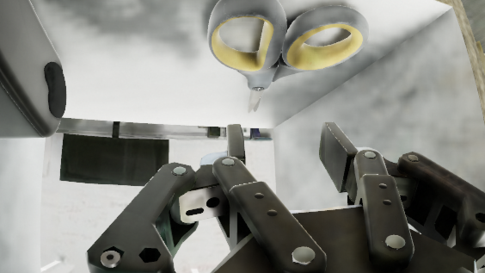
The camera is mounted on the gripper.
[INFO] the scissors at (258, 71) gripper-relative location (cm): 0.8 left; 2.6 up; 4.3 forward
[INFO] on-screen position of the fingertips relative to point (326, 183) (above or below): above
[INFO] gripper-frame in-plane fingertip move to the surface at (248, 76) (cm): 1.4 left; 2.0 up
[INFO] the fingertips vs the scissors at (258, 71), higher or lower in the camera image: lower
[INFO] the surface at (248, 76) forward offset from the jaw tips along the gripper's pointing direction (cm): 5.3
